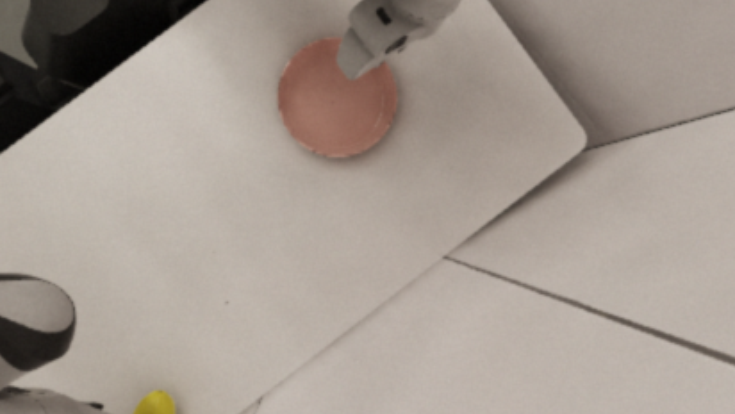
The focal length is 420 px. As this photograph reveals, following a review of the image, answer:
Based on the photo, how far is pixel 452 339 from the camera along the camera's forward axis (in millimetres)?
416

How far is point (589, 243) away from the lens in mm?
426

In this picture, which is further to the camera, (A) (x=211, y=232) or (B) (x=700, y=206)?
(A) (x=211, y=232)

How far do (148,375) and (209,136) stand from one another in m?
0.415

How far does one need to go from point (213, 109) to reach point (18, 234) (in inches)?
15.09

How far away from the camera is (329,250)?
717mm

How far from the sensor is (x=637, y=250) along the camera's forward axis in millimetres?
354

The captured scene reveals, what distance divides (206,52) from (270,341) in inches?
19.65

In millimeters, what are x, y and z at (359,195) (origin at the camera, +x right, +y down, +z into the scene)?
(-14, -19, 723)

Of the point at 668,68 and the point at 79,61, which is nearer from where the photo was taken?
the point at 668,68

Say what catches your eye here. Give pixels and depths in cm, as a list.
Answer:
- pink plate (371,99): 72.5 cm

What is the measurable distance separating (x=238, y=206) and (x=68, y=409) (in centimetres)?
35.8

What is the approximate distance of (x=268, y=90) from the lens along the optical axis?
0.719 meters

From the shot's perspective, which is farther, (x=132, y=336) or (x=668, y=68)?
(x=132, y=336)

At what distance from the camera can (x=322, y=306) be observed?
0.714 meters

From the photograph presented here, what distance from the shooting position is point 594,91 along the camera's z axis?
0.757 metres

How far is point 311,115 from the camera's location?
71.8 centimetres

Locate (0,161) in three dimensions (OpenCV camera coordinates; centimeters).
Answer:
(-60.9, -7.5, 68.8)
